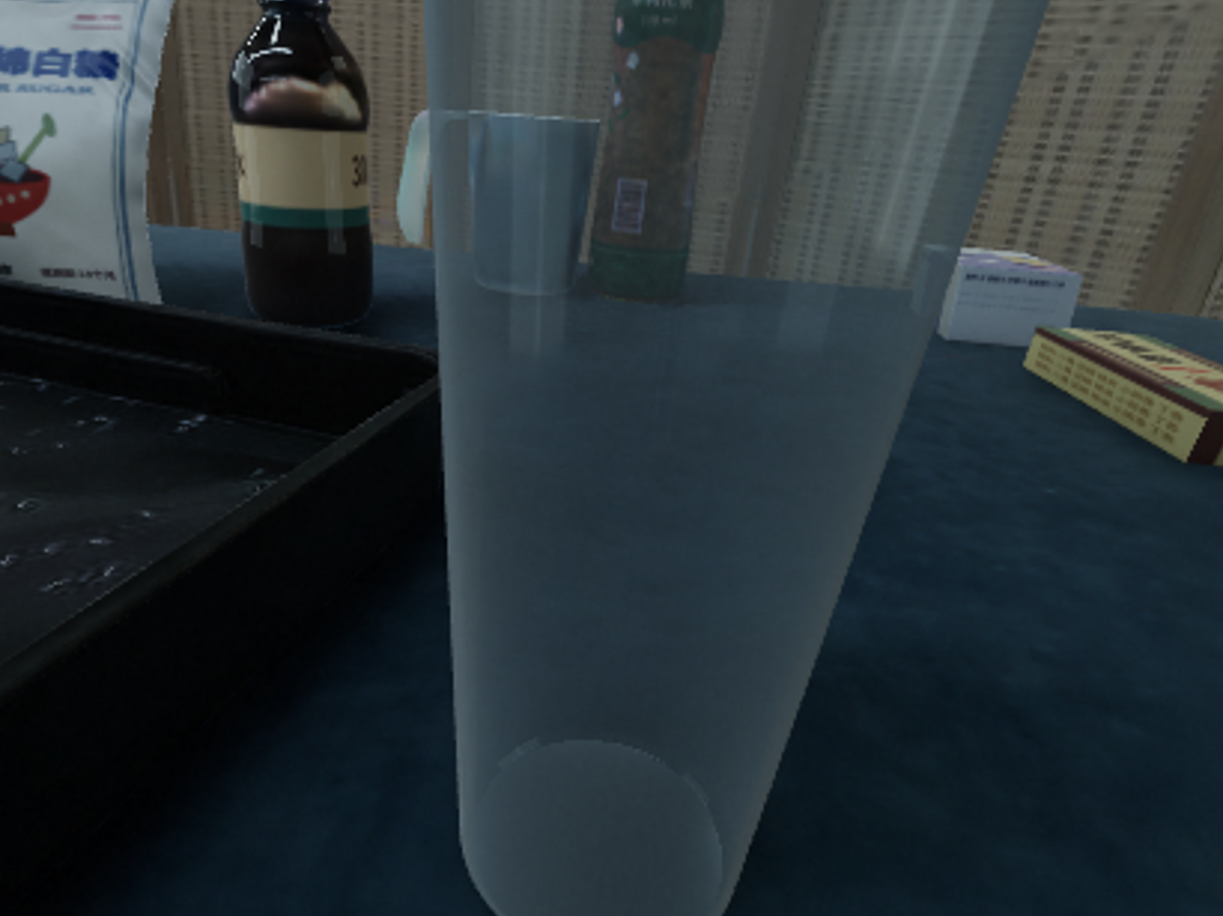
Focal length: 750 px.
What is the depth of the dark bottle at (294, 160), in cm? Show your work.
Actual span ≈ 5.6 cm
Opposite edges: (236, 162), (366, 159)
Span in the image = √((366 - 236)² + (162 - 159)²) = 130 px
Depth = focal length · actual span / span in the image = 750 · 5.6 / 130 = 32.3 cm
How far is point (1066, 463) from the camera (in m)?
0.270
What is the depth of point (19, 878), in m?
0.097
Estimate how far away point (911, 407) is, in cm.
31.6
